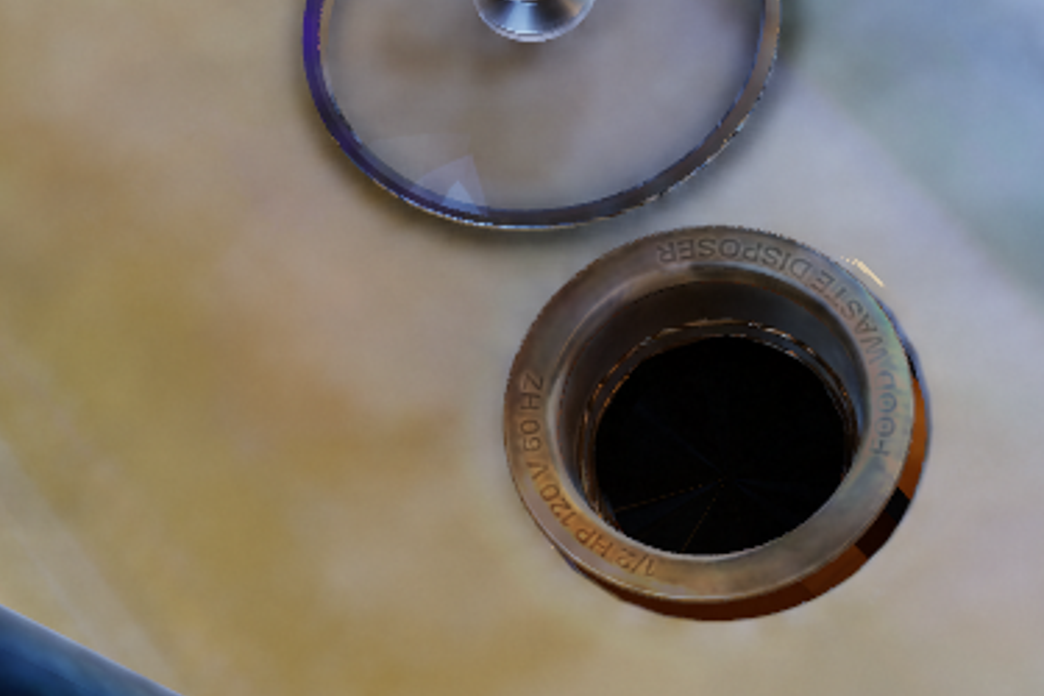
Does the sink drain at (755, 435) measure less than 30 cm from side to side? Answer yes or no.
Yes.
What's the distance to the glass pot lid at (583, 9) from the camera position?
63.4 cm.
The glass pot lid at (583, 9) to the sink drain at (755, 435), how far?
13.9 cm.
